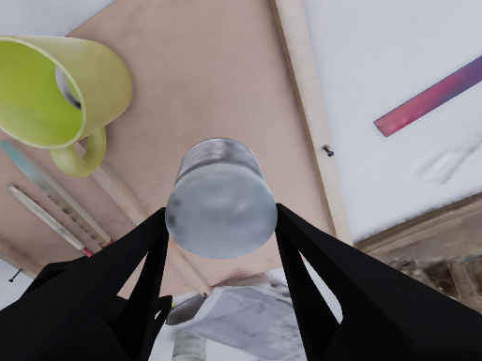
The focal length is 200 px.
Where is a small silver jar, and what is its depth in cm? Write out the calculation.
Pixel: (243, 156)
Edges: (181, 162), (257, 160)
Apparent size = √((257 − 181)² + (162 − 160)²) = 76 px
Physical size ≈ 5.0 cm
Depth = focal length × physical size / apparent size = 200 × 5.0 / 76 = 13.2 cm
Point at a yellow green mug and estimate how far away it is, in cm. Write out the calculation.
Pixel: (18, 89)
Edges: (14, 138), (82, 39)
Apparent size = √((82 − 14)² + (138 − 39)²) = 120 px
Physical size ≈ 9.7 cm
Depth = focal length × physical size / apparent size = 200 × 9.7 / 120 = 16.2 cm
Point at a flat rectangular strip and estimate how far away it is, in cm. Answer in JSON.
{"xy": [410, 115], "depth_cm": 24.2}
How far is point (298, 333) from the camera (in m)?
0.501
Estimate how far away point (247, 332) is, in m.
0.474
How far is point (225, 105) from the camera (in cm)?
23.6
